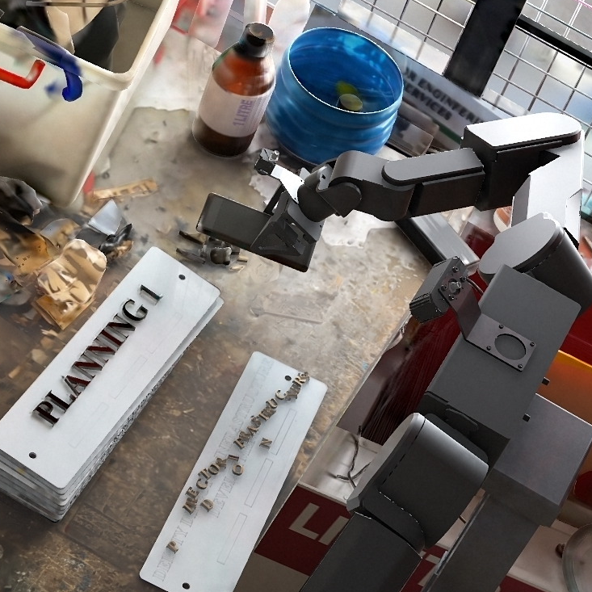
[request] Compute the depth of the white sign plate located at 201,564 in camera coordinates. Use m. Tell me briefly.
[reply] Somewhere near 2.62 metres.
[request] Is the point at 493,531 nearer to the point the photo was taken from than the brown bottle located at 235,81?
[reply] Yes
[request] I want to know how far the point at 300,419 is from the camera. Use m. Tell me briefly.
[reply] It's roughly 2.83 metres from the lens.
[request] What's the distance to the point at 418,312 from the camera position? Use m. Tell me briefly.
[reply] I'd estimate 2.38 metres.
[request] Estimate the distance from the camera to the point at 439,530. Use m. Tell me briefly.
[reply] Maybe 2.27 metres.
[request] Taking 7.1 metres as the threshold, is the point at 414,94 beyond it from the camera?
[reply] No
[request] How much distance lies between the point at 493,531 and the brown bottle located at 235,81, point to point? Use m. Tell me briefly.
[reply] ~0.86 metres
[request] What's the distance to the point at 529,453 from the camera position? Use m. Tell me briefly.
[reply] Approximately 2.48 metres.
